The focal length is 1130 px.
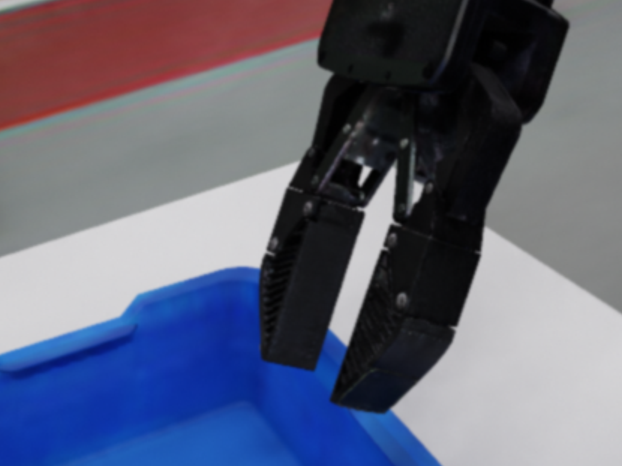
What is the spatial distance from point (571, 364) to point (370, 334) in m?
0.284

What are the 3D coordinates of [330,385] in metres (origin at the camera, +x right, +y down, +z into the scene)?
(0.010, 0.075, 0.554)

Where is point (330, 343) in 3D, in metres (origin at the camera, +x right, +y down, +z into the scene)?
(0.010, 0.055, 0.558)

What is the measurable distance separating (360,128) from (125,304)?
33.5 cm

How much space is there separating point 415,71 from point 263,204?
1.458 ft

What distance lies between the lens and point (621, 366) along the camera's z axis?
2.153 feet

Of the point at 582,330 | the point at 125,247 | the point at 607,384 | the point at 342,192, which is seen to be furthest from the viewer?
the point at 125,247

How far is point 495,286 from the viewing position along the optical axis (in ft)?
2.401

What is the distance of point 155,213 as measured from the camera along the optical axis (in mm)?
838

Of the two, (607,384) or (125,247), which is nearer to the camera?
(607,384)

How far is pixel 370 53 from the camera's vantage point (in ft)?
1.400

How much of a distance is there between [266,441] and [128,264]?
0.216 m

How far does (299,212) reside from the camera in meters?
0.462

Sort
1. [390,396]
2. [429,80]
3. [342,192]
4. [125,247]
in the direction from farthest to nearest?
[125,247]
[342,192]
[390,396]
[429,80]

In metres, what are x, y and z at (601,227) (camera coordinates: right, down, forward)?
(0.573, -0.011, 2.251)

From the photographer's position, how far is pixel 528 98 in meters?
0.418

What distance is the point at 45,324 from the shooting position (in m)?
0.723

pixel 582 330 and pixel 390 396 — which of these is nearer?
pixel 390 396

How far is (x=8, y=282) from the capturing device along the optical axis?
2.519ft

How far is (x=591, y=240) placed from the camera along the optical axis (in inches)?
87.02

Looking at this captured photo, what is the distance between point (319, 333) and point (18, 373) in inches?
7.56

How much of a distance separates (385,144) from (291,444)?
0.691ft

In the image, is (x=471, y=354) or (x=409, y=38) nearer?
(x=409, y=38)
